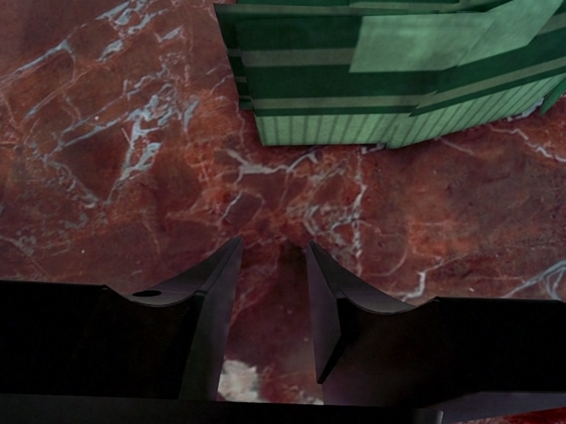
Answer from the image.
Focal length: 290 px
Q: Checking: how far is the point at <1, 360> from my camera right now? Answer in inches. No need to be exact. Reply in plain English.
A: The distance between the lens and the point at <1, 360> is 1 in.
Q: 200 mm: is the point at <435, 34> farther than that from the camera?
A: No.
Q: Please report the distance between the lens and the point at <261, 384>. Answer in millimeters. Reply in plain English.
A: The point at <261, 384> lies at roughly 154 mm from the camera.
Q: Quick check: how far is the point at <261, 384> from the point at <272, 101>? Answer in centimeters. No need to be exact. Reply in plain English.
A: The vector from the point at <261, 384> to the point at <272, 101> has a length of 14 cm.
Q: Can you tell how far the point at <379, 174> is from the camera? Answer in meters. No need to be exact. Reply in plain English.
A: Measured from the camera, the point at <379, 174> is 0.17 m away.
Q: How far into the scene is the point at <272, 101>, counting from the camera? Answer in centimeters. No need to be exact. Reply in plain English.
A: From where the picture was taken, the point at <272, 101> is about 12 cm away.
